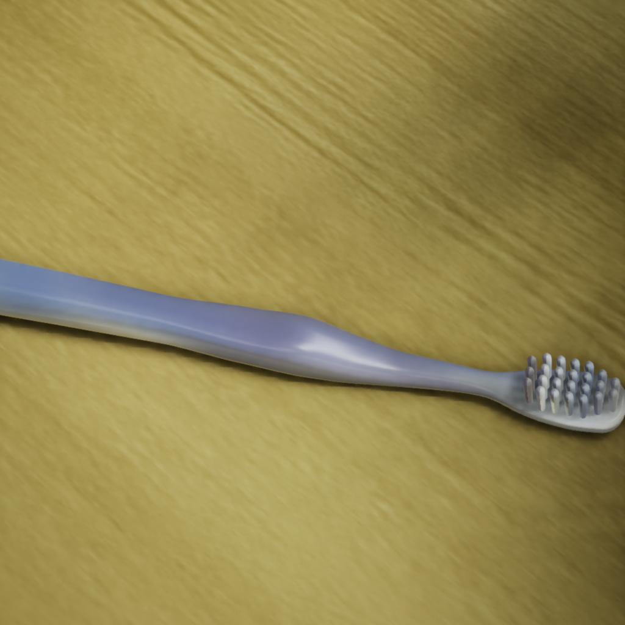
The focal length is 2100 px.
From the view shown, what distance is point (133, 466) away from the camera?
1.641 ft

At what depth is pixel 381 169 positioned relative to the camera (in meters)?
0.568

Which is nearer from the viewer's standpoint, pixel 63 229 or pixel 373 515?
pixel 373 515

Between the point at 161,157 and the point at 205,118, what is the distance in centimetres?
1.9

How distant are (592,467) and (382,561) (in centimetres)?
5.9

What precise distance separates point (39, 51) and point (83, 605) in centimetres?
18.7

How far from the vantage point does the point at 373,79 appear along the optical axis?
1.941ft

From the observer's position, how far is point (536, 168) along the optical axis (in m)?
0.570

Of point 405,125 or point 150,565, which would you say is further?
point 405,125

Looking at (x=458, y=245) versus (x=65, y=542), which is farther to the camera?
(x=458, y=245)

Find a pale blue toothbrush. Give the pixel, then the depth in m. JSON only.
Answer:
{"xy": [145, 312], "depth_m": 0.515}

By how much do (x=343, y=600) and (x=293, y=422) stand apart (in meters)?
0.052

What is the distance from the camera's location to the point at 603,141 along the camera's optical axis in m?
0.578

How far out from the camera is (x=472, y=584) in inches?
18.95

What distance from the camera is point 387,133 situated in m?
0.577

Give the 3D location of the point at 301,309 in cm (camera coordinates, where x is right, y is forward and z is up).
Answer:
(-0.3, 53.4, 0.1)

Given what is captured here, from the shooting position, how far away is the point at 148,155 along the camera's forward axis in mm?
569

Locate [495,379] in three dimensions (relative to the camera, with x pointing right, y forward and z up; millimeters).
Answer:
(45, 512, -16)
